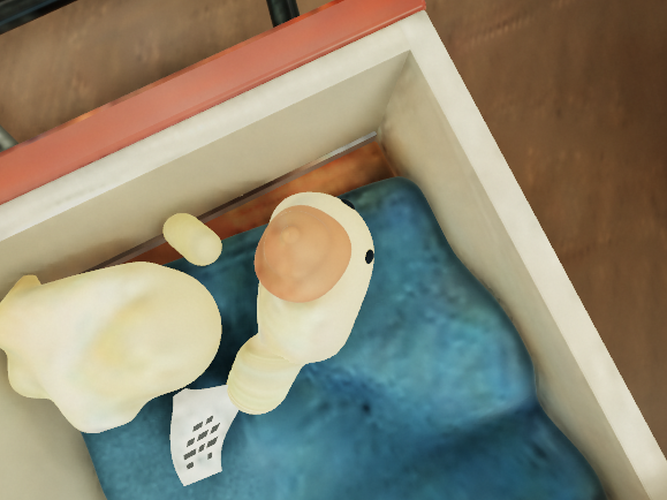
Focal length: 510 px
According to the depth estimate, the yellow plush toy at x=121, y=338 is 0.09 metres from the camera.
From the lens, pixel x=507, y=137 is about 0.18 metres away.
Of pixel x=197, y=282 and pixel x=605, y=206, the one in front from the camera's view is pixel x=197, y=282.
